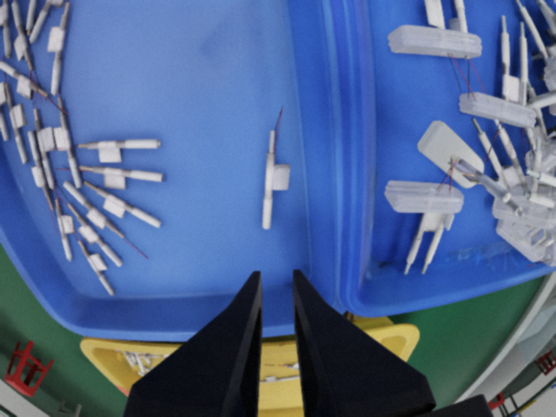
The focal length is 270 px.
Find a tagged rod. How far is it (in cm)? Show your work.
Position in the image: (281, 180)
Endpoints: (265, 167), (290, 168)
Apparent span = sqrt((290 - 265)^2 + (168 - 167)^2) = 25 px
True span ≈ 1.4 cm
Depth = focal length * true span / apparent span = 270 * 1.4 / 25 = 15.1 cm
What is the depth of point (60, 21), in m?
0.096
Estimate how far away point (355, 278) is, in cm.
15.1
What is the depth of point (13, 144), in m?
0.127
